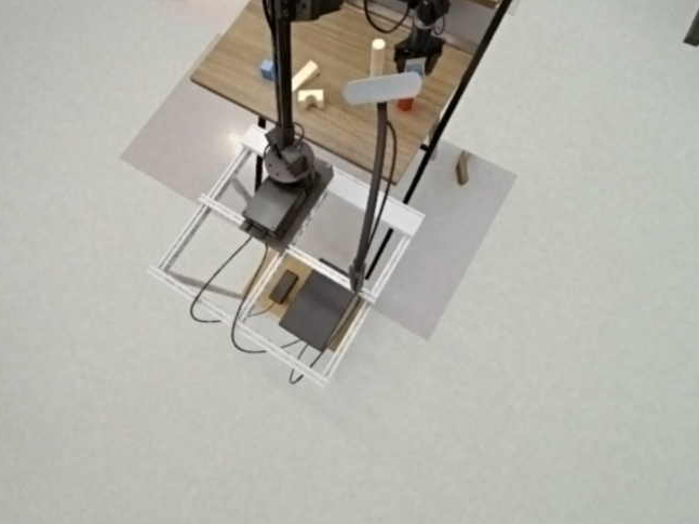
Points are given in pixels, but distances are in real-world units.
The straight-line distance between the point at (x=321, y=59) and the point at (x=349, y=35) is 107 mm.
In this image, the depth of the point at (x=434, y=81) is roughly 762 mm.
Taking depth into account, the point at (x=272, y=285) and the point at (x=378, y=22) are 937 mm apart.
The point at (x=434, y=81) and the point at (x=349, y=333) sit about 670 mm from each other.
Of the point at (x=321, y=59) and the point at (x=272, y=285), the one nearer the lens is the point at (x=321, y=59).
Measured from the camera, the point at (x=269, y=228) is 604 mm away.
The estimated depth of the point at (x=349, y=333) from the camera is 635 mm.
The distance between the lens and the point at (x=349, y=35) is 805 mm.
